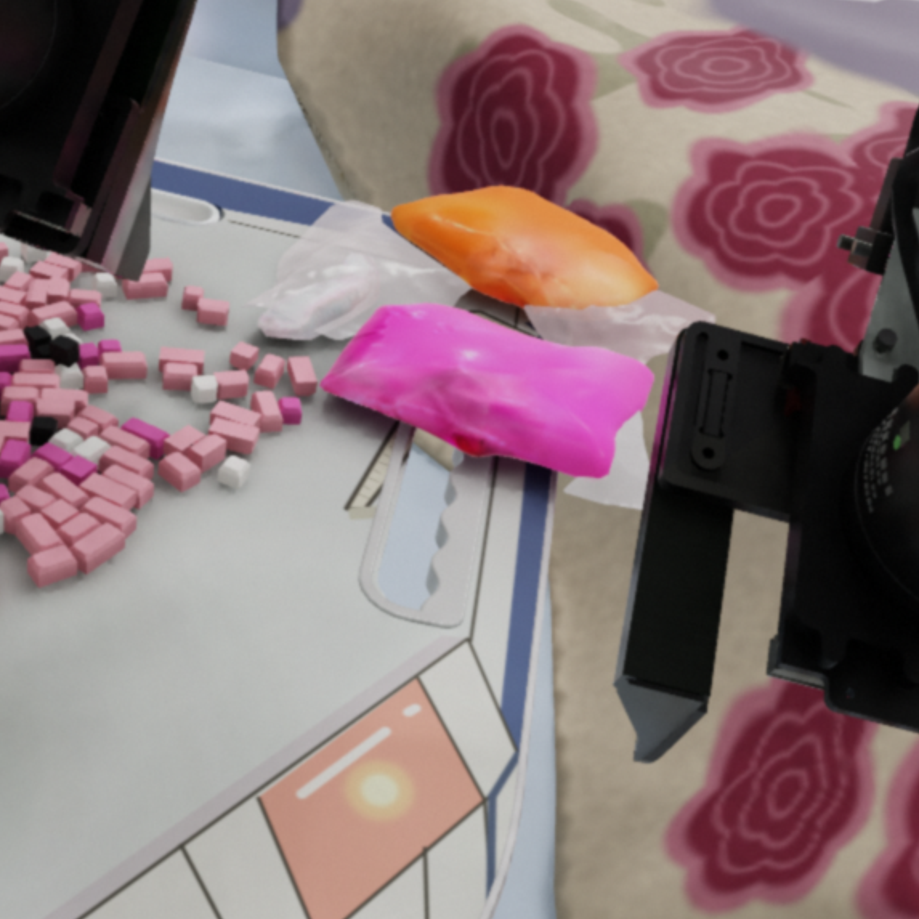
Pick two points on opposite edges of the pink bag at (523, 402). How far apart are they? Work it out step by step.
Physical span: about 12.1 cm
Endpoints: (345, 348), (642, 438)
Apparent span = sqrt((642 - 345)^2 + (438 - 348)^2) = 310 px
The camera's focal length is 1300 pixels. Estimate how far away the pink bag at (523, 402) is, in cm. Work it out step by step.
Depth = focal length * physical span / apparent span = 1300 * 12.1 / 310 = 50.7 cm
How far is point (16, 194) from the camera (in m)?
0.368
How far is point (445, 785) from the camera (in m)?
0.370
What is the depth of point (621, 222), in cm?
89.1
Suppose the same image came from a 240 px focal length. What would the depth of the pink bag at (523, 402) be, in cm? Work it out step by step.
Depth = focal length * physical span / apparent span = 240 * 12.1 / 310 = 9.4 cm
